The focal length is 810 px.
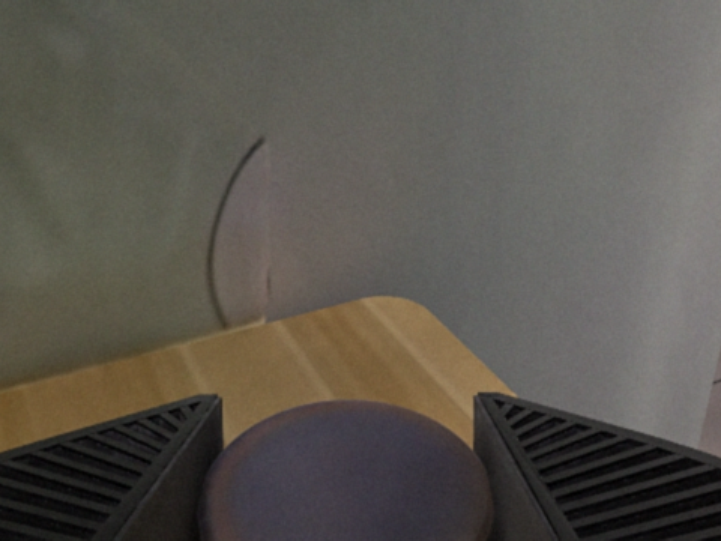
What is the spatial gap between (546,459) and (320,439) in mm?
29

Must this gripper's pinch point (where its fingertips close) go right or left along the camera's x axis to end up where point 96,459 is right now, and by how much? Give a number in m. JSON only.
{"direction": "left", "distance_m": 0.025}

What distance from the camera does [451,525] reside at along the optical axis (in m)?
0.085

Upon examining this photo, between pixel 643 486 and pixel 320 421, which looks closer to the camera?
pixel 643 486

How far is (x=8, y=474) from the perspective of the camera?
0.078 meters

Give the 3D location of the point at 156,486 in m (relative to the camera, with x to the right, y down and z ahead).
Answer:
(-0.018, 0.019, 0.072)

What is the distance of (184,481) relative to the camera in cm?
8.2

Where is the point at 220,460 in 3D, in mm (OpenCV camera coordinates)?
(-16, 22, 94)

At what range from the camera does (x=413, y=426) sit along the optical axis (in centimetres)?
9.9

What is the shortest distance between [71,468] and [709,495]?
0.191ft

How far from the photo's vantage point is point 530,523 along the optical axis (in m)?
0.068

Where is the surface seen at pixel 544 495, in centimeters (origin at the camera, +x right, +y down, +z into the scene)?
(1.6, 1.9, 6.9)

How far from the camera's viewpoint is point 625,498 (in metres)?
0.069

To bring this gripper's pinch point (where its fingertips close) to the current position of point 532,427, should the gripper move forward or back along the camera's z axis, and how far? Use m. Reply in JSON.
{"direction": "back", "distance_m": 0.017}

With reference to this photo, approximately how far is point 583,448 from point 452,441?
20 millimetres

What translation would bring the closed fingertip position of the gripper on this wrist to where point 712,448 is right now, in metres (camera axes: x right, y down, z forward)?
(0.638, 0.293, 1.346)

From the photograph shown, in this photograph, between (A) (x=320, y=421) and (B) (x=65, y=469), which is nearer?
(B) (x=65, y=469)

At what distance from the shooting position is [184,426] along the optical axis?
0.090 metres

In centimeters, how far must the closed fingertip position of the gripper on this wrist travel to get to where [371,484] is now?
1.6

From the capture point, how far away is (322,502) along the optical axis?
8.8cm

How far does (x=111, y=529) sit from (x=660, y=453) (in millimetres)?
52

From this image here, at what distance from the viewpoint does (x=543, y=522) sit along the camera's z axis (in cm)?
6.4

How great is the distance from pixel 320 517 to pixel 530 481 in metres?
0.025

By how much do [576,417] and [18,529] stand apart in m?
0.059
